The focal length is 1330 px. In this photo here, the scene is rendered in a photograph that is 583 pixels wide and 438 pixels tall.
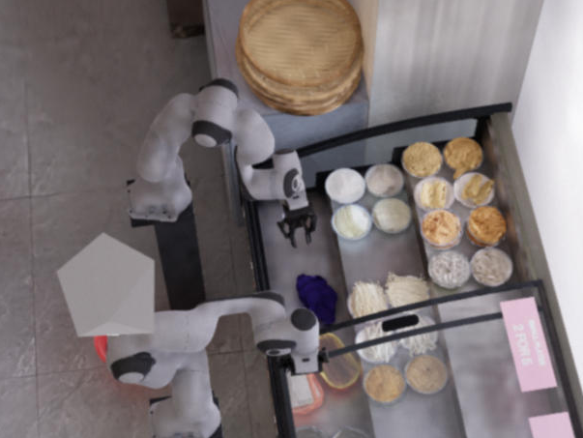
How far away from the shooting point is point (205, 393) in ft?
12.370

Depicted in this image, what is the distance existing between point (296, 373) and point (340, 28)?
1527 millimetres

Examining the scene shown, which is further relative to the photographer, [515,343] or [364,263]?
[364,263]

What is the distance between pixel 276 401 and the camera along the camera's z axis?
13.695 ft

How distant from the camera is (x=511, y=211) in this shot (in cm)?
433.3

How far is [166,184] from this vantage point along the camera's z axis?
432.2 centimetres

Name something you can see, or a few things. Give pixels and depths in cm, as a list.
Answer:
- tan food [423, 155]: 452.9 cm
- purple cloth [310, 295]: 450.4 cm
- bamboo tray [277, 37]: 471.8 cm

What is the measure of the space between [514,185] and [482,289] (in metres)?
0.397

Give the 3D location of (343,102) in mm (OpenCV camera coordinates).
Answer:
(186, -416, 4737)

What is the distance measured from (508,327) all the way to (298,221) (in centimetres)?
77.9

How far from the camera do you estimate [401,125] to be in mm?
4432

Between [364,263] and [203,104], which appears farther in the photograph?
[364,263]

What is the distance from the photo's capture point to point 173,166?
165.62 inches

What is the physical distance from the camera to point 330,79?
15.164 ft

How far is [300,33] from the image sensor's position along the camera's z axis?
15.526 ft

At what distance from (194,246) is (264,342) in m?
1.138

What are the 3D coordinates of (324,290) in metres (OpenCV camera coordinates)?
(0.112, 0.243, 4.525)
